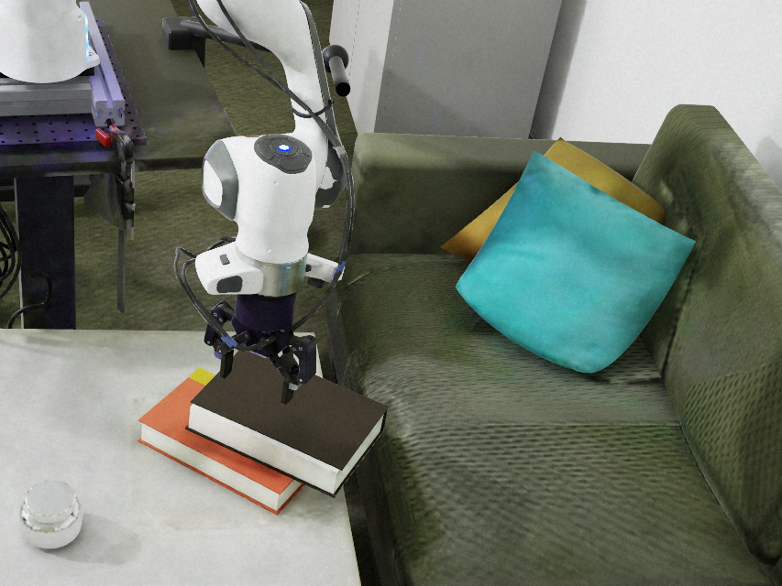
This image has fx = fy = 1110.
true width of the teal cushion near 593,302: 1 foot
the silver round container near 44,540 distance to camera: 5 feet
measured depth of the red book near 262,481: 5 feet
